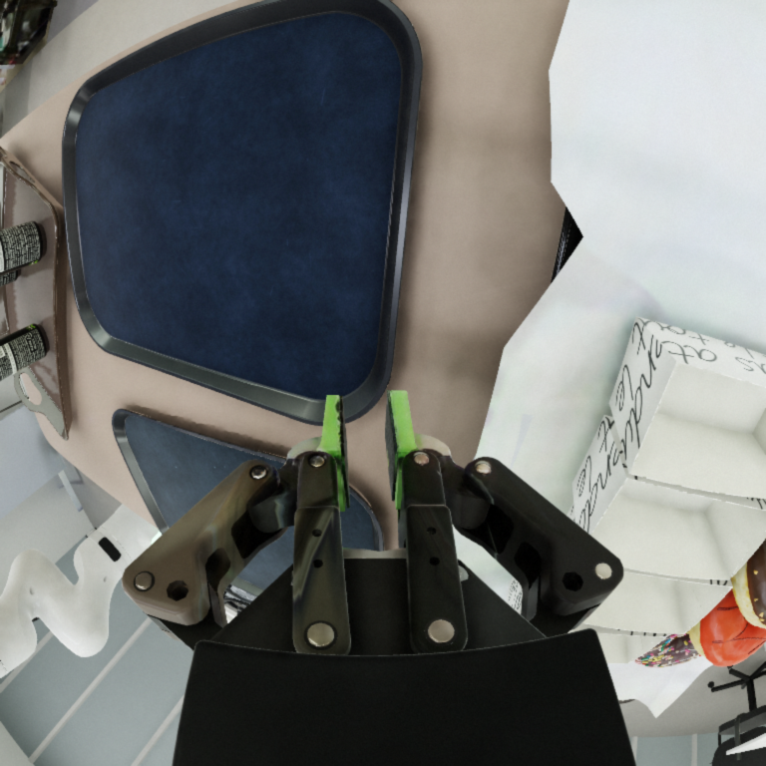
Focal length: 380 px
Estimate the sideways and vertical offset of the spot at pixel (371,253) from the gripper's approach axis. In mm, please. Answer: 2mm to the right, then 50mm up
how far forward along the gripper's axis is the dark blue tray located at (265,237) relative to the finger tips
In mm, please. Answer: 98mm
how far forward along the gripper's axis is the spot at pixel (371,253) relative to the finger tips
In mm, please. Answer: 72mm
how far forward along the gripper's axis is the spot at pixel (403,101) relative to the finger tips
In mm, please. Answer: 69mm
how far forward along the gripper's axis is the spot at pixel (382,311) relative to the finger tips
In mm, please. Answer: 67mm
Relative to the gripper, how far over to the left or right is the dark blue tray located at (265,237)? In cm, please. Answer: 6.1cm to the left
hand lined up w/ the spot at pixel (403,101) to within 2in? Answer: no
